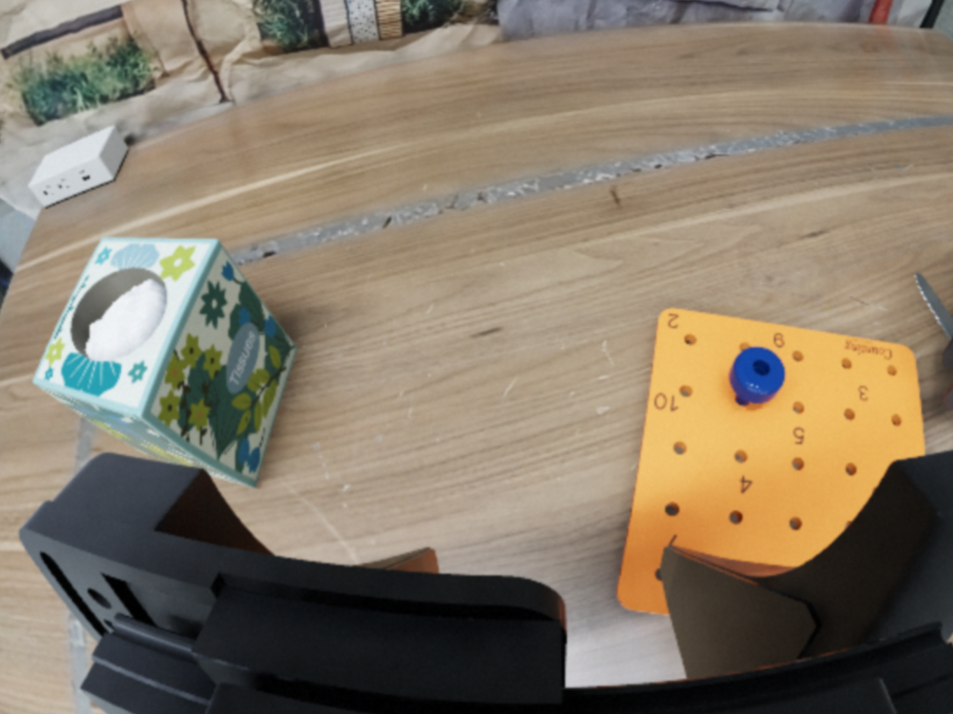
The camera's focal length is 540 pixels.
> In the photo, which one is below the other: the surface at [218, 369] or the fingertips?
the fingertips
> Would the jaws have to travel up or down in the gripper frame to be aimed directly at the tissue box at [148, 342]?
up
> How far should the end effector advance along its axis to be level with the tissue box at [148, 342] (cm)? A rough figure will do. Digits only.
10
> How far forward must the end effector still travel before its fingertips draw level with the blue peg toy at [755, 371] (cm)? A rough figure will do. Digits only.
17
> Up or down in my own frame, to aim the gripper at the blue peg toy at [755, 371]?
down
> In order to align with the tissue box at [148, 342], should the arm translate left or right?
left
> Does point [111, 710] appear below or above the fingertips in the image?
below
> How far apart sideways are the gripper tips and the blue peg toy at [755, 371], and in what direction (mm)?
right 129
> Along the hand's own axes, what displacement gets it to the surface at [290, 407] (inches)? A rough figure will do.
left 7, down 3, forward 7
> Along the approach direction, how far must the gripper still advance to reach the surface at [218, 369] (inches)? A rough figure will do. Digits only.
5
